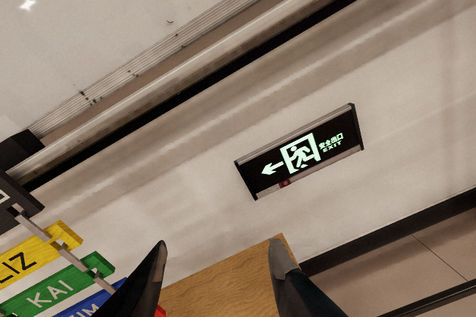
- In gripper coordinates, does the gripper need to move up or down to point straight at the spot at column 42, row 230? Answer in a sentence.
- In gripper coordinates, pointing straight at the spot at column 42, row 230 requires the gripper to move down.
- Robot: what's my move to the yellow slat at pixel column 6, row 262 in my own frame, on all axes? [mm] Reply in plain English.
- Should be 231 mm to the left, 123 mm down and 103 mm forward.
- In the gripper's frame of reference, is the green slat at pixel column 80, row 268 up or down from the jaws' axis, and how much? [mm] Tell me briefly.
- Target offset 140 mm down.
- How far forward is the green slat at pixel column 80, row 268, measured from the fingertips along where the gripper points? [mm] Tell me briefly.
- Approx. 110 mm.
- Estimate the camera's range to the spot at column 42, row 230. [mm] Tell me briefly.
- Maybe 235 mm.
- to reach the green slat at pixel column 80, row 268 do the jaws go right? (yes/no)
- No
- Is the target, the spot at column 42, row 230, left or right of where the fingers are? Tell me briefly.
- From what I can see, left.
